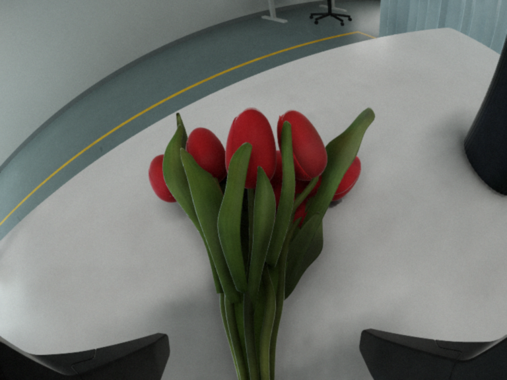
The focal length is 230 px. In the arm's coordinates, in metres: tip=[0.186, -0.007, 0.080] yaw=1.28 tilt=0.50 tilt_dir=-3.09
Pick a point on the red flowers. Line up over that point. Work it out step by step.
Red flowers: at (252, 211)
Where the gripper would land: (273, 347)
Offset right in the picture ~ -0.009 m
Offset up in the picture ~ 0.077 m
Picture right, in the arm's axes = (cos(yaw), sin(yaw)) = (cos(1.28), sin(1.28)) = (0.287, 0.958)
Picture up, in the arm's axes = (-sin(yaw), cos(yaw)) = (-0.958, 0.287)
Move = offset right * picture right + offset up * picture up = -0.009 * (0.287, 0.958) + 0.077 * (-0.958, 0.287) = (-0.076, 0.013) m
Goal = tip + move = (0.186, -0.007) + (-0.076, 0.013) = (0.110, 0.006) m
Distance to move = sqrt((-0.076)**2 + 0.013**2) = 0.077 m
Lined up already (within 0.02 m)? 0.077 >= 0.02, so no
